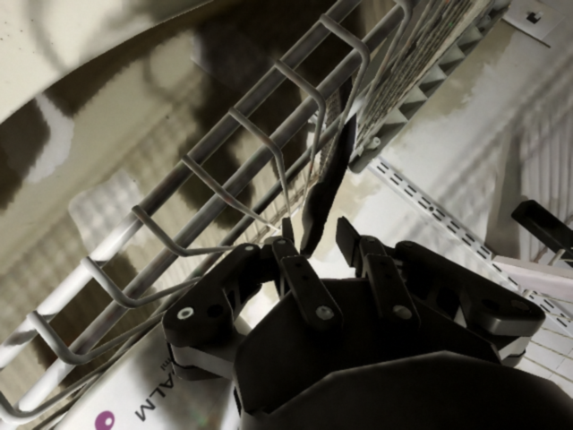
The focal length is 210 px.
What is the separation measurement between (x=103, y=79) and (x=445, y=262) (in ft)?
2.139

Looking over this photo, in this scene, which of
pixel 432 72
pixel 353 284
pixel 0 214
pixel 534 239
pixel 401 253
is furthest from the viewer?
pixel 0 214

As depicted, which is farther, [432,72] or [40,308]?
[432,72]

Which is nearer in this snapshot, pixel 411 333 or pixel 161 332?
pixel 411 333

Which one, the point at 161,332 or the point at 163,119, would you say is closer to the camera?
the point at 161,332

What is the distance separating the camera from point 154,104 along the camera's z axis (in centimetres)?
43.6

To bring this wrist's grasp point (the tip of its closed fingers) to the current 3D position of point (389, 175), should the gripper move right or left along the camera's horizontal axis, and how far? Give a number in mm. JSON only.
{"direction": "right", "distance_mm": 164}

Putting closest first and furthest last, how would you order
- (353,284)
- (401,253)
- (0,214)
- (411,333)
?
(411,333)
(353,284)
(401,253)
(0,214)

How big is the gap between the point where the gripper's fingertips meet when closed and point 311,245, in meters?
0.029

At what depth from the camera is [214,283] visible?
0.289ft

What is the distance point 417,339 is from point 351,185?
1.172ft

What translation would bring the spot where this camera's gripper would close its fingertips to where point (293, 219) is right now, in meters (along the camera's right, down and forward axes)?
(-0.010, -0.003, 0.230)

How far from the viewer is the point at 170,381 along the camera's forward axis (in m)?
0.099

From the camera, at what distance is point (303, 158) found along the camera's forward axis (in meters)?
0.131

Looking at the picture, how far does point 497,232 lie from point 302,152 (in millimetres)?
380

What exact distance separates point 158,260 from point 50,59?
24.5 cm

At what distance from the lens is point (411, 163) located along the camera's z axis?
0.402 m

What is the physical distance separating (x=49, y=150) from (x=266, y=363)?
0.630 meters

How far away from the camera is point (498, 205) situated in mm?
387

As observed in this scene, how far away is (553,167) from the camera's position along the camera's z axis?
1.280ft

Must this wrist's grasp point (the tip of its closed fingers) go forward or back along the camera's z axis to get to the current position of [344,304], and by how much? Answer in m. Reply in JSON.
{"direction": "back", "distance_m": 0.089}

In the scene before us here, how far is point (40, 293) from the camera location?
1.326ft

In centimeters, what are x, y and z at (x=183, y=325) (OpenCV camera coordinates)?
(-3.3, 3.6, 6.9)

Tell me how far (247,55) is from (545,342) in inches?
29.73

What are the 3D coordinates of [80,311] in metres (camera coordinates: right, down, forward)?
(-0.384, 0.179, 0.398)

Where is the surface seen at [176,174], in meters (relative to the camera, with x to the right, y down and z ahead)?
(-0.041, -0.015, 0.079)

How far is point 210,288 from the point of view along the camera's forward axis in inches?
3.35
